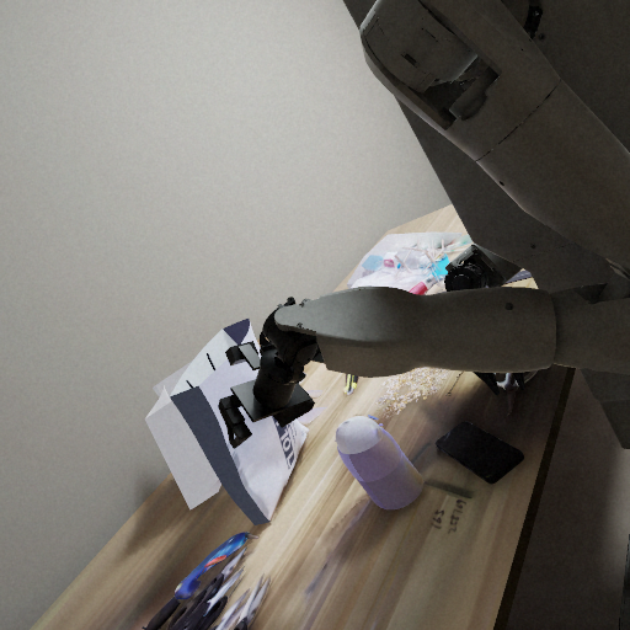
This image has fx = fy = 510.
Input: Determine the distance from the black phone at (462,448) to the spot at (578,271).
Output: 35.0 centimeters
Input: How far from the camera would you say the spot at (367,362) is?
Output: 63.6 centimeters
Input: Find the distance between the spot at (211,345) and the camera.
Output: 113.2 centimeters
Input: How far apart are the spot at (524,291) and the spot at (211,345) in real space, point to point?
Output: 71.9 centimeters
Input: Which one is more distant from the lens: the spot at (524,291) or the black phone at (462,448)?
Output: the black phone at (462,448)
Input: Find how much deeper the spot at (578,271) is than the spot at (423,30) in this image.
Output: 24.8 centimeters
